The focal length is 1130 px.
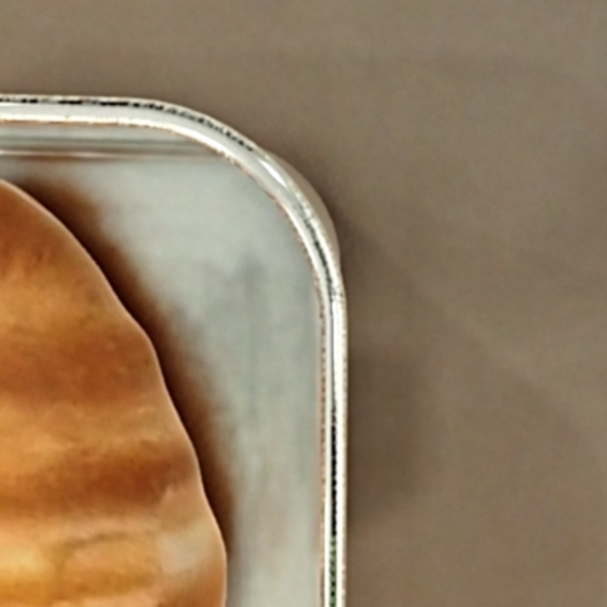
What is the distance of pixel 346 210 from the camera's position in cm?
20.9

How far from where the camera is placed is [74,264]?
199 millimetres

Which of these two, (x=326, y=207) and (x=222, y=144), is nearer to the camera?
(x=222, y=144)

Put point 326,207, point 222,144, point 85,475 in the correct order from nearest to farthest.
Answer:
point 222,144
point 85,475
point 326,207

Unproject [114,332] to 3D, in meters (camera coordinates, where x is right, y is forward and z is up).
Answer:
(-0.033, 0.199, -0.005)

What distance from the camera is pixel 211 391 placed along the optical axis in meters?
0.218

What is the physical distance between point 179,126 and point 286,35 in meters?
0.063

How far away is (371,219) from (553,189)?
0.034 meters

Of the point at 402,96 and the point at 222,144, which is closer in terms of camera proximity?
the point at 222,144

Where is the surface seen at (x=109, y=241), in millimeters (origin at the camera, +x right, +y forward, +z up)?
(-36, 215, 12)

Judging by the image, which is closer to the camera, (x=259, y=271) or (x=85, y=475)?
(x=85, y=475)

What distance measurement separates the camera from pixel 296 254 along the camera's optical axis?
0.210 m

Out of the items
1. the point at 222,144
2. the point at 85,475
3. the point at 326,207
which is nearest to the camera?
the point at 222,144

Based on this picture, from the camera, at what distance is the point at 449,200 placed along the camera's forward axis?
0.205m

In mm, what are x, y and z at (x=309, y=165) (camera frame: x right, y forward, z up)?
(1, 209, 25)

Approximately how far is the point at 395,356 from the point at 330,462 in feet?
0.202

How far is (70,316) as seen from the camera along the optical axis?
19.4cm

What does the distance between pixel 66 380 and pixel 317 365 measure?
0.048 m

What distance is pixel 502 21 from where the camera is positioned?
19.8 cm

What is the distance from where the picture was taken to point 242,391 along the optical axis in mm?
217

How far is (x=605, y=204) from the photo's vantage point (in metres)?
0.201
